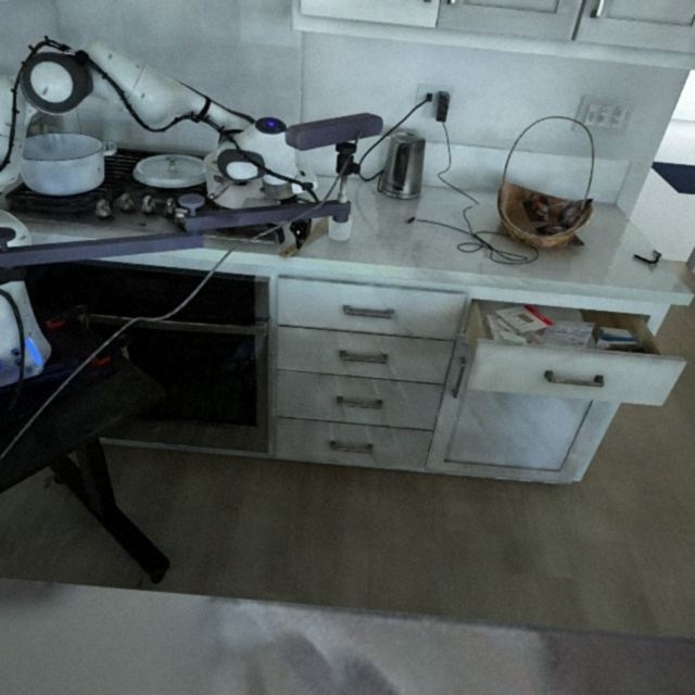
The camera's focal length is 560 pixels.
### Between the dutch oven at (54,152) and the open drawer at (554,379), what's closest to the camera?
open drawer

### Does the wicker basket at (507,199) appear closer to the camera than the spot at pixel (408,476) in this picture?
yes

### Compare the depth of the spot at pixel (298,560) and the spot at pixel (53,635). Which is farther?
spot at pixel (298,560)

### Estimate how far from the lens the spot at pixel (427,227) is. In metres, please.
1.73

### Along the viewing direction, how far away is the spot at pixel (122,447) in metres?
2.14

